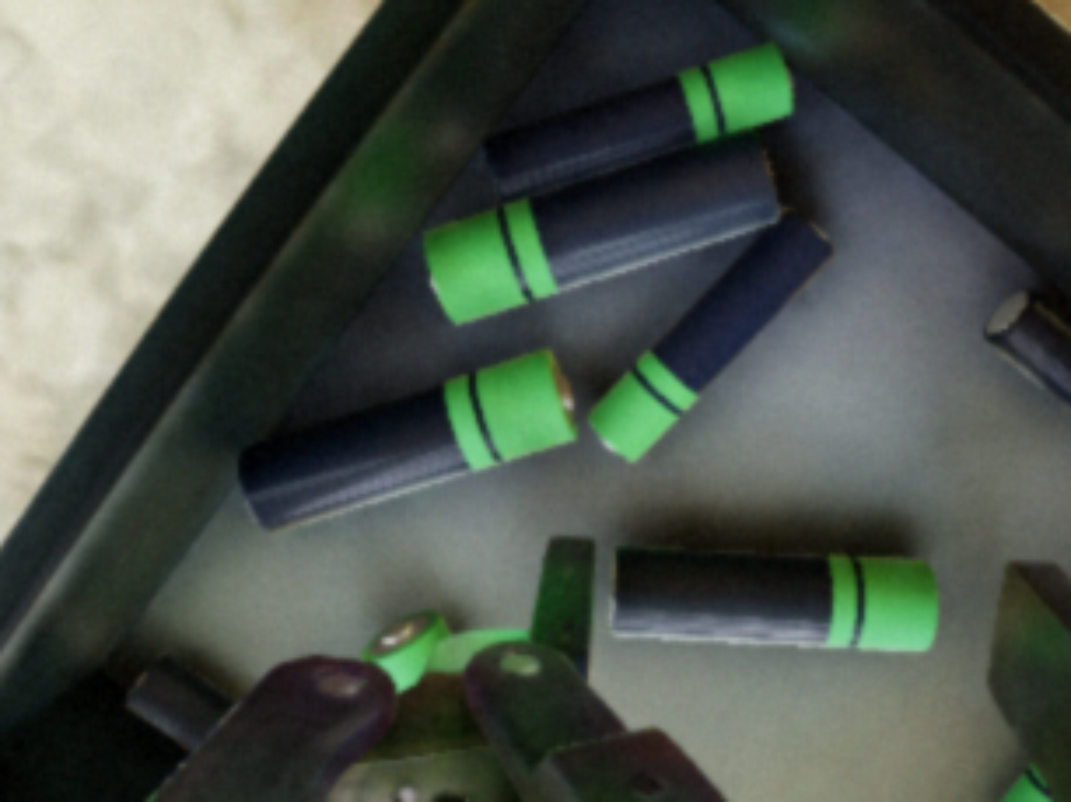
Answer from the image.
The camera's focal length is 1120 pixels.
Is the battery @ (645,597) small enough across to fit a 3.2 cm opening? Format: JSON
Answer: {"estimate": true}
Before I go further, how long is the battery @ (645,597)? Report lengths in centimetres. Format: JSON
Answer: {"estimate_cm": 4.9}
